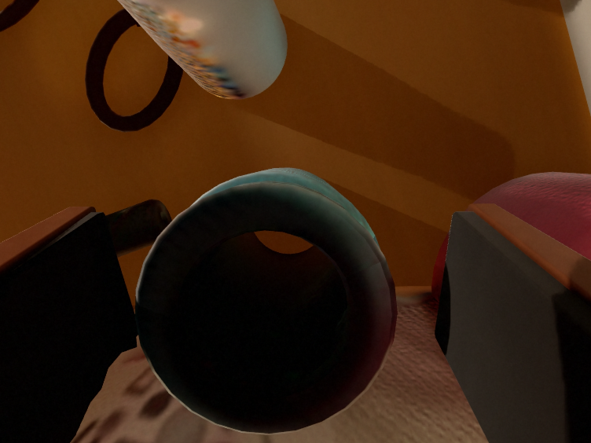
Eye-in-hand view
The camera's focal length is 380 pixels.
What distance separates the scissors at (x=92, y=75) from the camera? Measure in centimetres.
15.8
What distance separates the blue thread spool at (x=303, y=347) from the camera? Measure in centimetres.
7.6
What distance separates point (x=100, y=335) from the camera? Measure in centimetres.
6.2
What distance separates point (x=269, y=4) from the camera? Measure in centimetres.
11.3
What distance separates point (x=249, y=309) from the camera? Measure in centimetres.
9.6
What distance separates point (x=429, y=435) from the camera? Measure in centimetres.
9.6
